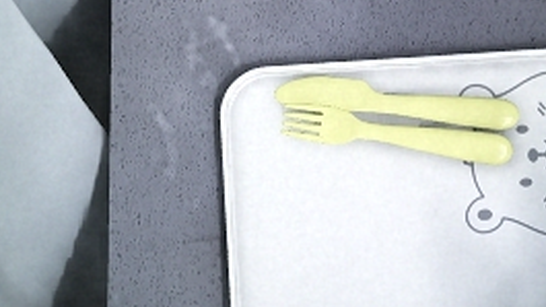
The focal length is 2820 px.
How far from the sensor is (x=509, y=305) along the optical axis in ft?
6.171

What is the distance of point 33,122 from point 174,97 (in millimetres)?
269

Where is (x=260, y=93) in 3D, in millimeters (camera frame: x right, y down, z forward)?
(-8, -40, 1906)

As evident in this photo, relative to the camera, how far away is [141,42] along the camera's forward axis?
6.296 feet

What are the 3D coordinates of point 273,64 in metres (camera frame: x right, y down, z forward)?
(0.000, -0.060, 1.913)

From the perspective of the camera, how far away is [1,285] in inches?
70.22

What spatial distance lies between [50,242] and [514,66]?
1.094 feet

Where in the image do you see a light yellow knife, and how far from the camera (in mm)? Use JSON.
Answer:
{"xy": [464, 116], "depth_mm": 1889}

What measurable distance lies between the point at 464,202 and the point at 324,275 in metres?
0.106

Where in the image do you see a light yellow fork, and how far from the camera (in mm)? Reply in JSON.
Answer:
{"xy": [485, 147], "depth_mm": 1885}

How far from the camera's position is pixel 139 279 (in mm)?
1900

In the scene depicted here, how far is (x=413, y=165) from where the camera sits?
1.895 metres

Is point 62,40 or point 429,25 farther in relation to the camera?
point 62,40

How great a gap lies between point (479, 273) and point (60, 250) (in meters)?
0.291

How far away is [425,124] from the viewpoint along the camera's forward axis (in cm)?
189.8

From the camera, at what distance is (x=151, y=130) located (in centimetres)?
191.1

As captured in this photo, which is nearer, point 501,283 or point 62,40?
point 501,283

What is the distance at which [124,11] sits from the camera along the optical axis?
1.922 m
